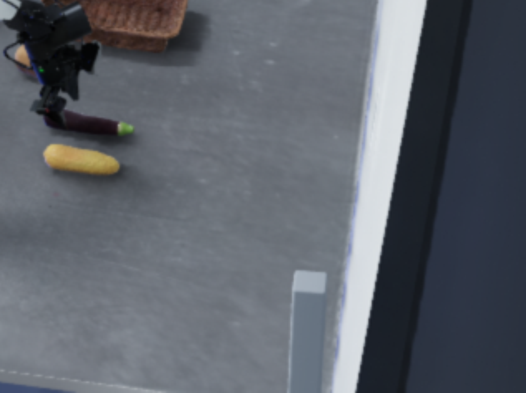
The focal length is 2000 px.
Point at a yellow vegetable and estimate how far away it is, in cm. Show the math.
Pixel: (55, 160)
Endpoints: (43, 154), (119, 168)
Size in pixels = √((119 − 43)² + (168 − 154)²) = 77 px
Physical size ≈ 13.7 cm
Distance from the camera = focal length × physical size / size in pixels = 2000 × 13.7 / 77 = 355.8 cm
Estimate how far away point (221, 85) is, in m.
3.825
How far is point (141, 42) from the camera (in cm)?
387.8
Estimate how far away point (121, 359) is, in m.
3.189
